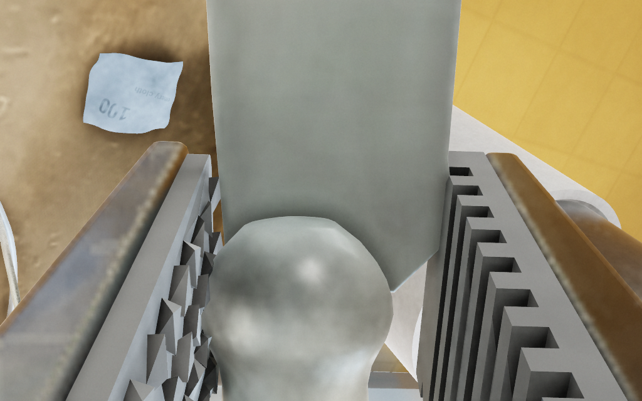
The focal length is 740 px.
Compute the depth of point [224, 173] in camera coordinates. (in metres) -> 0.061 m.
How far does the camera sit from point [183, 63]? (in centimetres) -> It's about 43.8 cm away.
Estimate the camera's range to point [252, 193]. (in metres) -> The camera is 0.062 m from point [252, 193].
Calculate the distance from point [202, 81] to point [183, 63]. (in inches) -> Best guess: 0.7 in.
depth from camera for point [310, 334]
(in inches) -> It's about 2.4 in away.
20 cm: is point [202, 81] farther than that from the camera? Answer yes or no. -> Yes.
